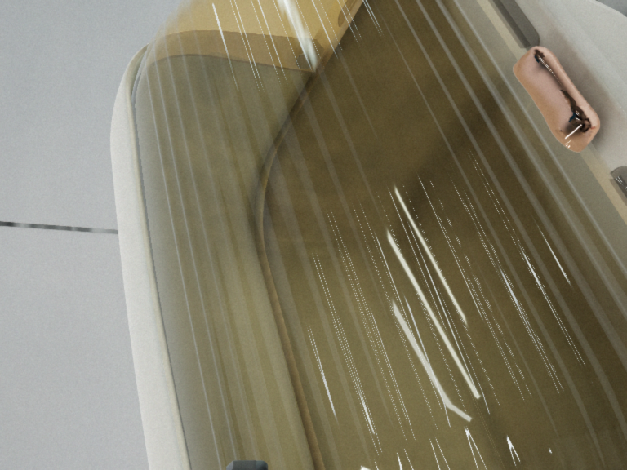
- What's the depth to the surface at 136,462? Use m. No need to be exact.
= 0.57
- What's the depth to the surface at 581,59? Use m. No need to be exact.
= 0.24
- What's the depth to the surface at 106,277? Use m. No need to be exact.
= 0.53
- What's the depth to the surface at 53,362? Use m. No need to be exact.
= 0.52
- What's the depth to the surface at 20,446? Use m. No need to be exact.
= 0.52
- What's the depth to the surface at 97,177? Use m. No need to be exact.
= 0.51
